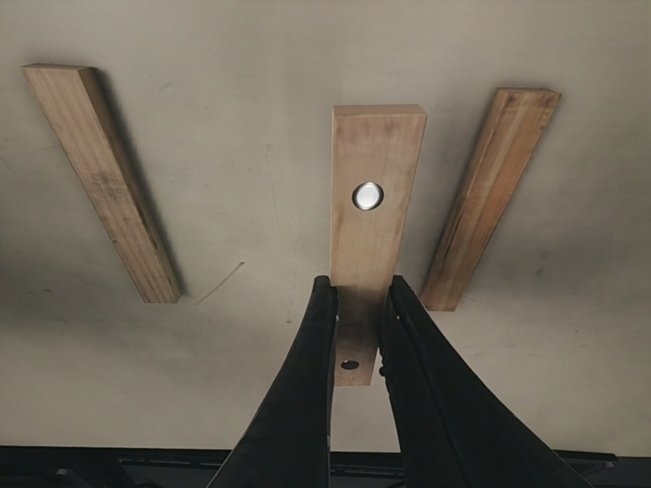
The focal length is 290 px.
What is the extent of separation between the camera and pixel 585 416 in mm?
267

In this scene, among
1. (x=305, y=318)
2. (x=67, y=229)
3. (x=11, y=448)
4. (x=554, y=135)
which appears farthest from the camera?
(x=11, y=448)

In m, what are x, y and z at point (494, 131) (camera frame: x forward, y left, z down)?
(0.100, -0.058, -0.038)

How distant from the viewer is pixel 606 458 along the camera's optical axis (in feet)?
1.06

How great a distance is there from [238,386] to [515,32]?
25.9cm

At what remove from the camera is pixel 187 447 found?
31.8 cm

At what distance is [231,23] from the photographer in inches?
3.44

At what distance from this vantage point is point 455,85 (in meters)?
0.10

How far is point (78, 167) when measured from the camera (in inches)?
4.27

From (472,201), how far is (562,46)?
54 mm

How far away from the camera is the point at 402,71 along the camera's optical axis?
3.75 inches

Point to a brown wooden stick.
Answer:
(530,111)

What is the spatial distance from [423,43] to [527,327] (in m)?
0.17

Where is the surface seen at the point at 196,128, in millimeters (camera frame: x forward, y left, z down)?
(107, 47, -42)

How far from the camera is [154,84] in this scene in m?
0.10

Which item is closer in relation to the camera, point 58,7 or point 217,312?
point 58,7

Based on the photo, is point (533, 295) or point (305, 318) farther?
point (533, 295)

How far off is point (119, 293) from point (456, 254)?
0.584 feet
